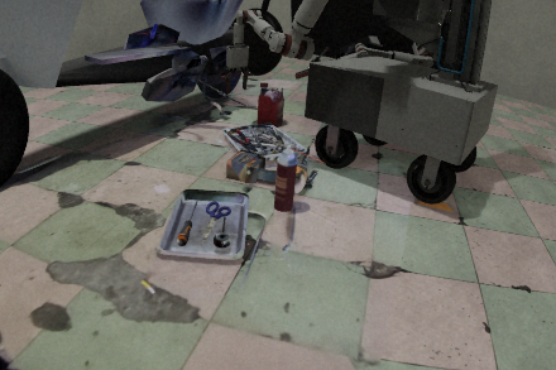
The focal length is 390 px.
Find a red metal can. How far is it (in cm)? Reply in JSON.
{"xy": [271, 111], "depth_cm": 178.6}
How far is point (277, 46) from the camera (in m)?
1.141
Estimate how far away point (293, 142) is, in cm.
158.1
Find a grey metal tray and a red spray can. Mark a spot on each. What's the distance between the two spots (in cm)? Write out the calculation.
Grey metal tray: pixel (236, 230), depth ~ 101.7 cm
Red spray can: pixel (284, 193), depth ~ 110.1 cm
Gap in the image plane ~ 16.0 cm
Depth gap = 110.1 - 101.7 = 8.4 cm
Straight-line distance = sqrt(gap in the image plane**2 + depth gap**2) = sqrt(16.0**2 + 8.4**2) = 18.1 cm
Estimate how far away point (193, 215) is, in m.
1.068
